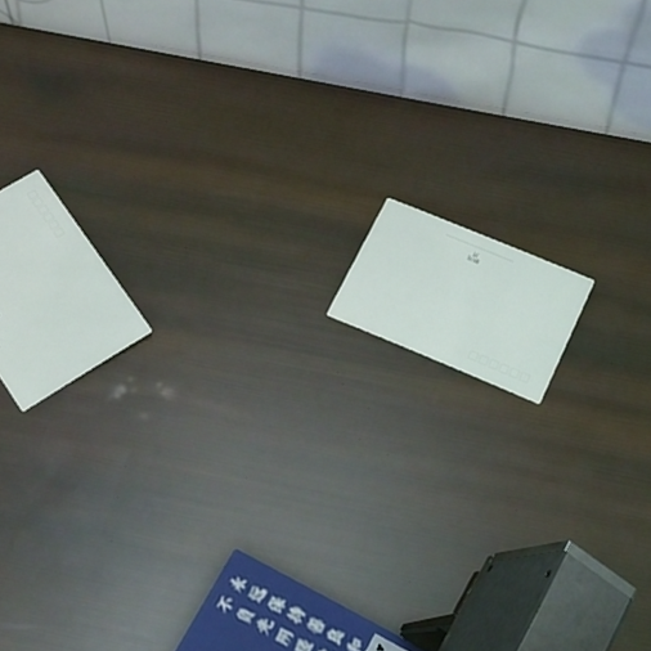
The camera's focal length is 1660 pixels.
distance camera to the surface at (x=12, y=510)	99 centimeters
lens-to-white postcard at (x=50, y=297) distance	104 centimeters
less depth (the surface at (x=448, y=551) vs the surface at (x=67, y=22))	the surface at (x=448, y=551)
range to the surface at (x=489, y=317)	103 centimeters
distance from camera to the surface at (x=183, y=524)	98 centimeters
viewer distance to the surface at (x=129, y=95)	111 centimeters
